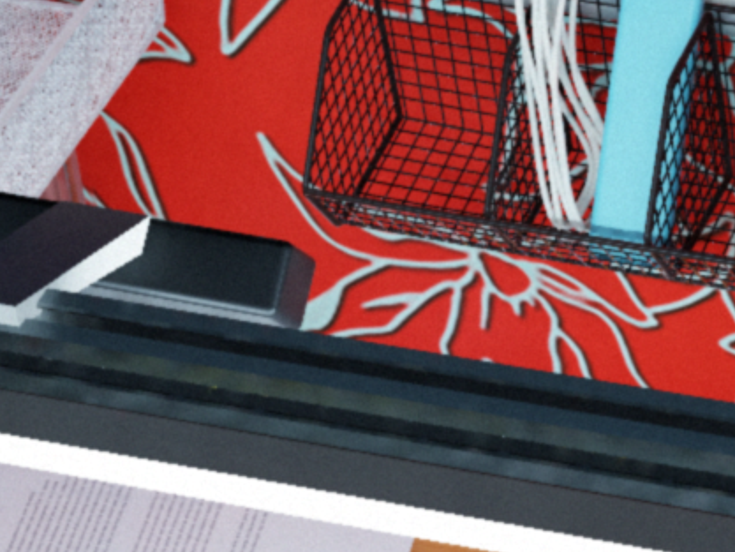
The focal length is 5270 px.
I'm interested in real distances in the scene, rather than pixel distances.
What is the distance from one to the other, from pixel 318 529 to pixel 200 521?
0.079 m

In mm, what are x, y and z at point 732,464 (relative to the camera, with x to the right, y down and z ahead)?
(133, 69, 1922)

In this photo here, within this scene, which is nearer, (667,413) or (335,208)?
(667,413)

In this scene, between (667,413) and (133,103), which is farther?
(133,103)

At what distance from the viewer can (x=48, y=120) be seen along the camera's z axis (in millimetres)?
3128

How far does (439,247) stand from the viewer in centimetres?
338.9

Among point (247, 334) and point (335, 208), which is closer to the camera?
point (247, 334)

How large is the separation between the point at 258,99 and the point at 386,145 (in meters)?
0.137

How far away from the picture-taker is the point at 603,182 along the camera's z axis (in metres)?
3.135

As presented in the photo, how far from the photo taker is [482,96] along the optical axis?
10.641 feet

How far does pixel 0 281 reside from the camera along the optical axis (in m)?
2.051

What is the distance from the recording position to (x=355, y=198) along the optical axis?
313.6 centimetres

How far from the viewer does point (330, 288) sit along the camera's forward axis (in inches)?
135.72

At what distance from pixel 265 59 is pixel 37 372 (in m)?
1.319

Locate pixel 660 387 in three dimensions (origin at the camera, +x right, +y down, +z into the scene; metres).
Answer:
(0.188, 0.071, 3.384)

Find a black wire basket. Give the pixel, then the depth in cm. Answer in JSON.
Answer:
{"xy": [727, 157], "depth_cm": 318.3}

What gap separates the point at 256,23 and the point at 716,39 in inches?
13.38

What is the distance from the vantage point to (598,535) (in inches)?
77.58
